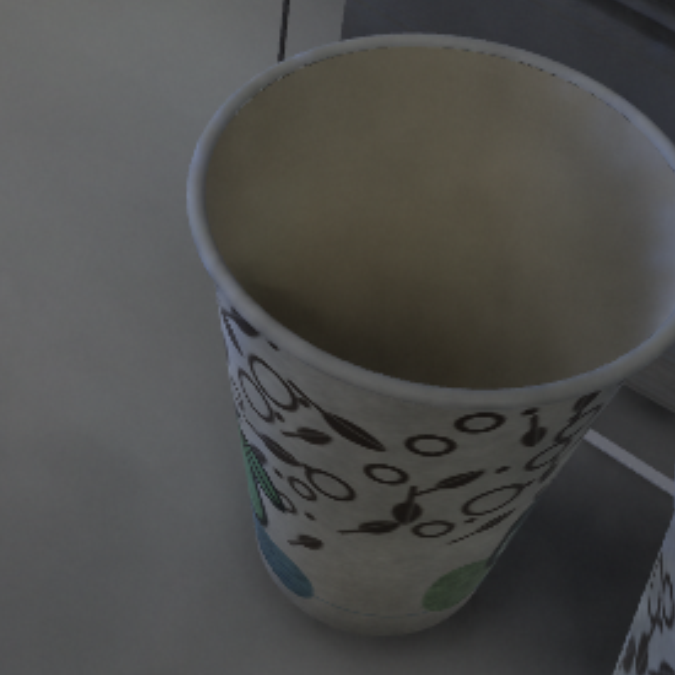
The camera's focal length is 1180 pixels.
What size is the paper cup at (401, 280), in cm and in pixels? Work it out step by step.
True size: about 10.1 cm
Edges: (246, 475), (572, 68)
Size in pixels = sqrt((572 - 246)^2 + (475 - 68)^2) = 521 px
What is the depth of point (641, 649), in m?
0.196
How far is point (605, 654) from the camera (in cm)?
27.3
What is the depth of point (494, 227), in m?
0.253
